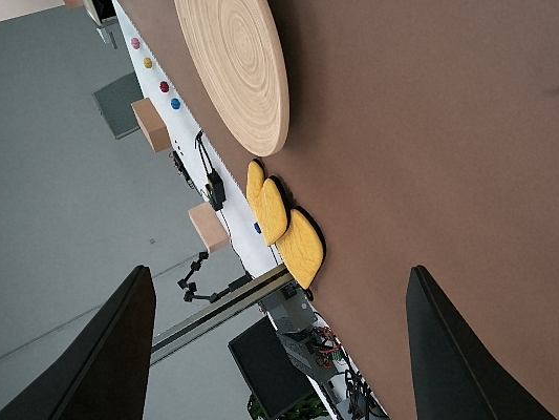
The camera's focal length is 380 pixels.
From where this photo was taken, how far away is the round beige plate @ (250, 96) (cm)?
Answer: Its depth is about 56.1 centimeters.
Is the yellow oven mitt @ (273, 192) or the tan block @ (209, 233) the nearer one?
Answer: The yellow oven mitt is nearer.
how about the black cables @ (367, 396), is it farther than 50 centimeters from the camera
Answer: yep
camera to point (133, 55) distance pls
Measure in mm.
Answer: 1494 millimeters.
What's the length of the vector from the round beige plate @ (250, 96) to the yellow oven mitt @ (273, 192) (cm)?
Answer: ~16.7 centimeters
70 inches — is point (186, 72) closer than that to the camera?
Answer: yep
